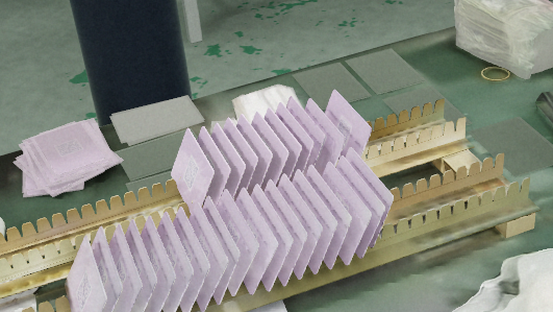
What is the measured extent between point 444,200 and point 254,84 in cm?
33.2

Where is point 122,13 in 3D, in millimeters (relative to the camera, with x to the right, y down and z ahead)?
(-219, -202, 1287)

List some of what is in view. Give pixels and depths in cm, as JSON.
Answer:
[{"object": "translucent sleeve", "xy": [378, 73], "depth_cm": 108.7}, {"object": "purple card", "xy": [197, 172], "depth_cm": 83.7}]

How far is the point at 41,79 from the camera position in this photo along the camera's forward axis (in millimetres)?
2731

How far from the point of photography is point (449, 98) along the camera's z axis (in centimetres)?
103.2

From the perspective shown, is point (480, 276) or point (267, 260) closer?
point (267, 260)

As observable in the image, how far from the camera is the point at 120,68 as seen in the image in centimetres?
133.7

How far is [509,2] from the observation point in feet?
3.503

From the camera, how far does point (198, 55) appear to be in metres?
2.769

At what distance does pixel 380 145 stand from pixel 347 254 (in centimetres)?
19.8

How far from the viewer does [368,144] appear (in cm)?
93.5

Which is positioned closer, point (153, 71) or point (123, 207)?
point (123, 207)

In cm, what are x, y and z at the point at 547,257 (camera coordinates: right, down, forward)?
(22.8, 8.5, 77.2)

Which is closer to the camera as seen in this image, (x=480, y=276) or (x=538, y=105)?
(x=480, y=276)

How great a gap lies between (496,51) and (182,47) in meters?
0.517

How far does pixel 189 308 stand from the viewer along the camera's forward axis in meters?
0.723

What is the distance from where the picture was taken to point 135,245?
74.5 centimetres

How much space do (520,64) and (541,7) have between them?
0.230ft
